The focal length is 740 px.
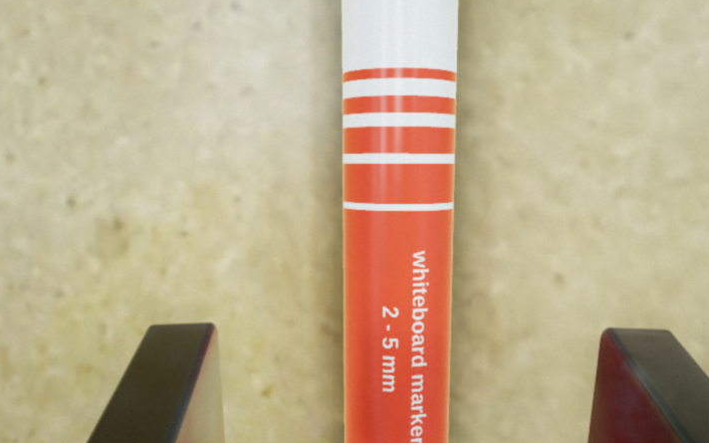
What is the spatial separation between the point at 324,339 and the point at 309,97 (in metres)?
0.042

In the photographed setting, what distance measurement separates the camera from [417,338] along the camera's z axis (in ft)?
0.367

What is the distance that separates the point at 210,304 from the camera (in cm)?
12.9

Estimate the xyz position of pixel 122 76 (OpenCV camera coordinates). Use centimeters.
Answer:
(-4.0, -2.5, 12.6)

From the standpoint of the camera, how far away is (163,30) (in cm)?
12.6

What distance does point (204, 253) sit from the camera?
0.422 feet

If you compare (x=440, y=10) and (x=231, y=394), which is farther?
(x=231, y=394)

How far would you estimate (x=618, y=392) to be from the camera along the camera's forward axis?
0.245 feet

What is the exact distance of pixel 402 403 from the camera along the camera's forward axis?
11.3cm

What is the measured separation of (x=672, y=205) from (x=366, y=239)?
0.184 feet

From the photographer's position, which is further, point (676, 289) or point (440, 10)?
point (676, 289)

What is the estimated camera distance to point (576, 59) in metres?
0.126

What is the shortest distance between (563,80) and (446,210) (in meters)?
0.034

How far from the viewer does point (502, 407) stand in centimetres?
13.1

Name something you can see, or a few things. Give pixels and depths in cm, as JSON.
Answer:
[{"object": "red marker", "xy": [378, 296], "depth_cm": 11.2}]

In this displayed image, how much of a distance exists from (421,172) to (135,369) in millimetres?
55

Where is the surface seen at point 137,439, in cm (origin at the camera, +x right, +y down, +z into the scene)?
(-1.7, 1.7, 5.9)
